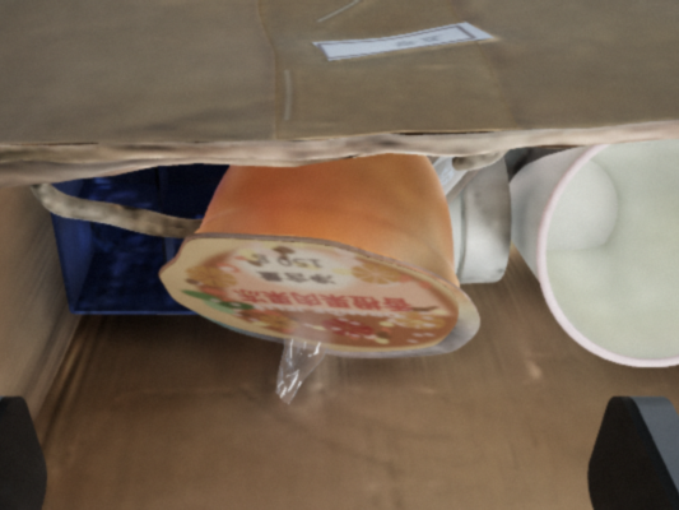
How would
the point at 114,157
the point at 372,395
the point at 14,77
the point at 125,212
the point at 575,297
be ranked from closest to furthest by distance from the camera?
1. the point at 114,157
2. the point at 14,77
3. the point at 125,212
4. the point at 372,395
5. the point at 575,297

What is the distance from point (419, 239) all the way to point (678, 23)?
0.077 m

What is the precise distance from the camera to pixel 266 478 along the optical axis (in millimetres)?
222

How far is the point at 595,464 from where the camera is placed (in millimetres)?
114

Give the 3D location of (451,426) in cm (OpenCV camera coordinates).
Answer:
(3.6, 5.5, 23.8)

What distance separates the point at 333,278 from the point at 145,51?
6.9 cm

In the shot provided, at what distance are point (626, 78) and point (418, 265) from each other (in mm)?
60

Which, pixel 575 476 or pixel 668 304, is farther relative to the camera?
pixel 668 304

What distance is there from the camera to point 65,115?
12.8 centimetres

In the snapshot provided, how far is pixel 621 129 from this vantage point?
0.126 metres

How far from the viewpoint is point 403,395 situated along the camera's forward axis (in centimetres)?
24.7

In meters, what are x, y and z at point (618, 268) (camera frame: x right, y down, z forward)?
(0.107, 0.005, 0.284)

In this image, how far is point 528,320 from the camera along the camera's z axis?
27.4cm

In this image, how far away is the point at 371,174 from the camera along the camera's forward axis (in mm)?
179

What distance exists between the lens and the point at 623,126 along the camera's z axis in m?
0.126

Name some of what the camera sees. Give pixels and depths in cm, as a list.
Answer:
- orange jelly cup [322, 273]: 18.2 cm

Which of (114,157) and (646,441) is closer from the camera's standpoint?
(646,441)

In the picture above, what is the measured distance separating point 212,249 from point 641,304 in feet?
0.521
